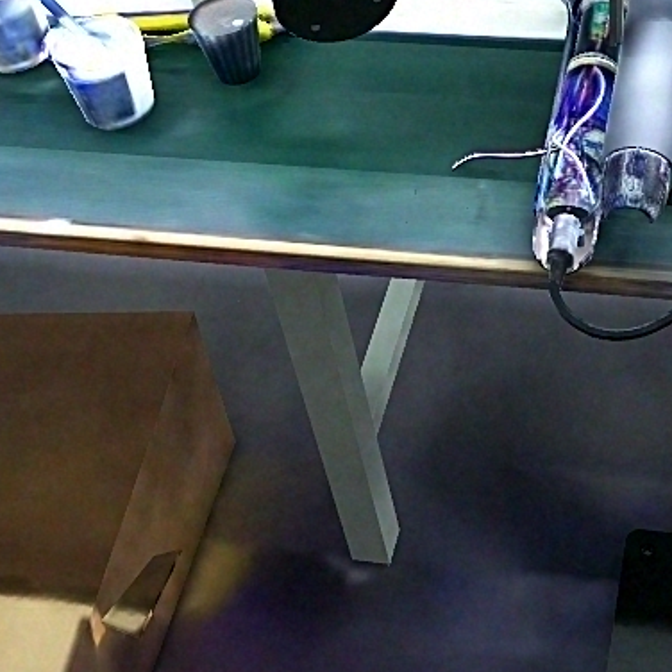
Planning a pinch grasp: is the small white container near (x=104, y=61) narrower than the 80 mm finger gap? (yes/no)
=> yes
How long is the small white container near (x=104, y=61) at its longest point?
=> 75 mm
The small white container near (x=104, y=61) or the grey handle cover shell near (x=649, y=115): which one is farther away from the camera?
=> the small white container
Measure the straight-line distance from the small white container near (x=104, y=61) to the grey handle cover shell near (x=649, y=115).
=> 364 mm
